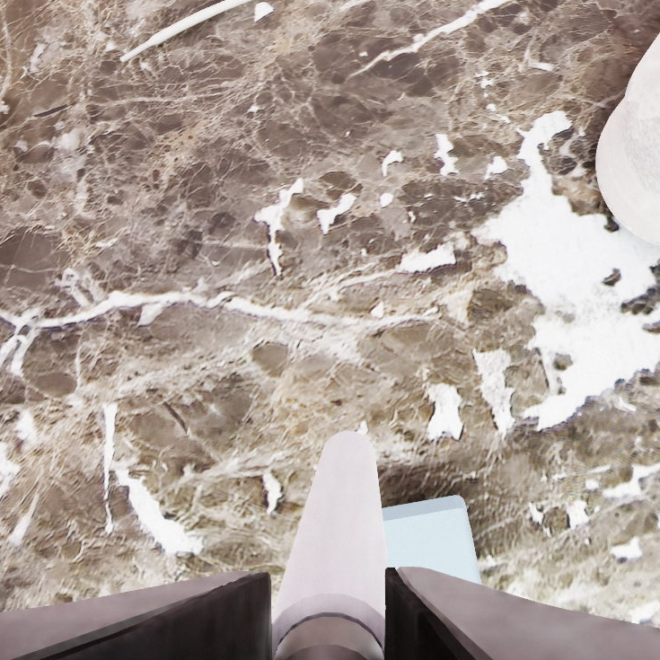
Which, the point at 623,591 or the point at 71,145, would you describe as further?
the point at 71,145

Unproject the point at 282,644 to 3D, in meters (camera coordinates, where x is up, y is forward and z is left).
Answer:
(-0.032, 0.072, 0.005)

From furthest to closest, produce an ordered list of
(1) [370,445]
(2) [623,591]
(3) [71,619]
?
(2) [623,591] > (1) [370,445] > (3) [71,619]

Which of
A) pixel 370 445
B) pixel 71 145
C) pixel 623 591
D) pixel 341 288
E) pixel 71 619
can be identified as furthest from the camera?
pixel 71 145

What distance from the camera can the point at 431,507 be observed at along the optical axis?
0.847 feet

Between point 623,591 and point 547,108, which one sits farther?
point 547,108

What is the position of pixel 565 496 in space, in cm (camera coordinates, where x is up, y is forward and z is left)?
(-6.8, 28.6, -9.6)

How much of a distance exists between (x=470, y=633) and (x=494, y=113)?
32.9 centimetres

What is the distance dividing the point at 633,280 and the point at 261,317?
0.529ft

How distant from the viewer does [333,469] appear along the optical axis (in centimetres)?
14.7

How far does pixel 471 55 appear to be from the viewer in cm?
34.0

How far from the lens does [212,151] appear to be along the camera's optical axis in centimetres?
34.8

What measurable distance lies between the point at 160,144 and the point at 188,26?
0.200ft

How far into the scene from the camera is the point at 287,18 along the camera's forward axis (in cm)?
35.9

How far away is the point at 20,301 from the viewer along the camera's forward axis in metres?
0.34

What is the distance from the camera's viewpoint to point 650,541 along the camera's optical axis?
0.28 meters

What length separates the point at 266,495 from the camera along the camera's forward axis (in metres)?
0.30

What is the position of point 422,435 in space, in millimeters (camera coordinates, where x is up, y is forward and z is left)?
(-44, 301, -39)

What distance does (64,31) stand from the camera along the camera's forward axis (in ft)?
1.24

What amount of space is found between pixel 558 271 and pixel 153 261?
0.18 m

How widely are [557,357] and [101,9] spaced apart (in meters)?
0.28

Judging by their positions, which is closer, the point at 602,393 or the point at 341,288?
the point at 602,393

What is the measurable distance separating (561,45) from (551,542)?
0.728 ft
